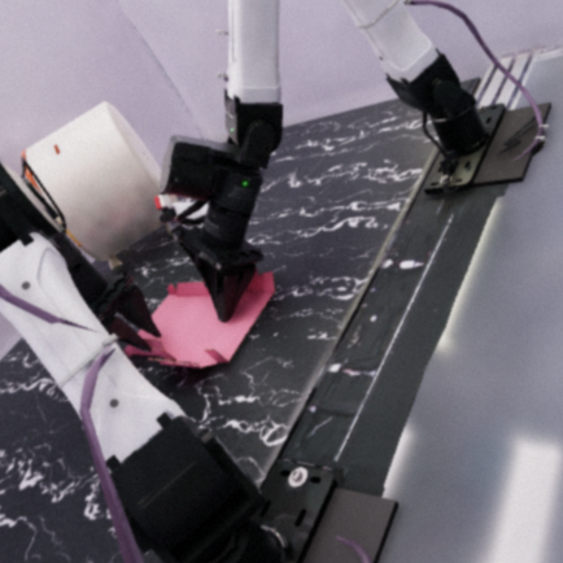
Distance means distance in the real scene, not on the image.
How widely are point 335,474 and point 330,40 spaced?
35.83 inches

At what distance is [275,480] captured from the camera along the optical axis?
563mm

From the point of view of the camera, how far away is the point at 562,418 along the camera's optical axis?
0.478 meters

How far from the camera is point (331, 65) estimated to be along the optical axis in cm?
121.6

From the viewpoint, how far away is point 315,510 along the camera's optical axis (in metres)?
0.517

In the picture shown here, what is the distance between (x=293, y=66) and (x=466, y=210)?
2.160 feet

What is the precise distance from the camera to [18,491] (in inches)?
30.72

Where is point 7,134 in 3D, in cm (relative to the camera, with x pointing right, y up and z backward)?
(-52.7, 28.4, -118.2)

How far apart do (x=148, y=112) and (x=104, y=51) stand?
161mm

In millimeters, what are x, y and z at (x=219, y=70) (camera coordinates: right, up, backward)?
(-138, 475, -1348)

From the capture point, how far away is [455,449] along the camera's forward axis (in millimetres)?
507

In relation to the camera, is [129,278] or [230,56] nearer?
[230,56]

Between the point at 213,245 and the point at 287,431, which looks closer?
the point at 287,431

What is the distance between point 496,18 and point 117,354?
2.864ft

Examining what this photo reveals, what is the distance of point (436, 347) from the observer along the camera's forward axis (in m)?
0.604

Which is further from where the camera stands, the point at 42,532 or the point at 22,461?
the point at 22,461

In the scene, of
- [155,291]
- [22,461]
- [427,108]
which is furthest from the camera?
[155,291]

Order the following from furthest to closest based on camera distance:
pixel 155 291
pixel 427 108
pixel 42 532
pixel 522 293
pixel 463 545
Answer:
1. pixel 155 291
2. pixel 427 108
3. pixel 42 532
4. pixel 522 293
5. pixel 463 545

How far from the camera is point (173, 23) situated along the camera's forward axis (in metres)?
1.316

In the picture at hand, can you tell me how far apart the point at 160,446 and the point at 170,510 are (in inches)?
1.73

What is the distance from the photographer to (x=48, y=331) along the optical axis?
0.476 meters

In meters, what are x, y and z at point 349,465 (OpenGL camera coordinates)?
(0.062, -0.166, -0.551)

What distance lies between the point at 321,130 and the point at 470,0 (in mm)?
358
